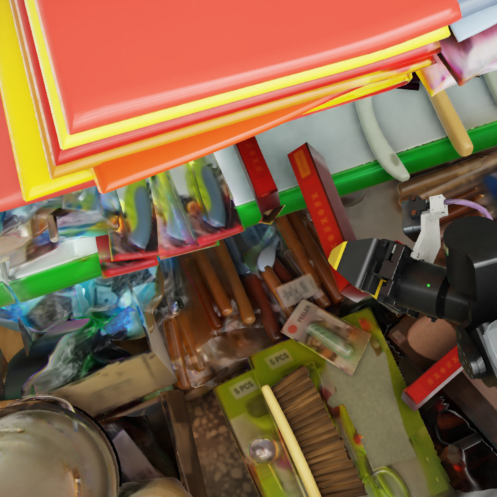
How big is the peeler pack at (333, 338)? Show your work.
Actual size ≈ 13.3 cm
Edge pixels: (291, 313), (361, 355)
Apparent size = √((361 − 291)² + (355 − 313)²) = 82 px
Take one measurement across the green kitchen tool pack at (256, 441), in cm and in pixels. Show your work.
Actual size ≈ 6.4 cm
Edge pixels: (238, 449), (276, 433)
Apparent size = √((276 − 238)² + (449 − 433)²) = 41 px
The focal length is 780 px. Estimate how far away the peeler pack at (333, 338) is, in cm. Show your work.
Distance = focal length × actual size / apparent size = 780 × 13.3 / 82 = 126.5 cm
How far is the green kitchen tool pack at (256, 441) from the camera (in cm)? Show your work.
Distance = focal length × actual size / apparent size = 780 × 6.4 / 41 = 121.8 cm
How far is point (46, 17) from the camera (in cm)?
72.0
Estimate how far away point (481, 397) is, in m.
1.196
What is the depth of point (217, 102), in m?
0.708
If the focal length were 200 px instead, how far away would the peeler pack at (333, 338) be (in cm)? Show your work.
Distance = focal length × actual size / apparent size = 200 × 13.3 / 82 = 32.4 cm
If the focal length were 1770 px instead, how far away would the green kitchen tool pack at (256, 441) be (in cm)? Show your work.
Distance = focal length × actual size / apparent size = 1770 × 6.4 / 41 = 276.3 cm
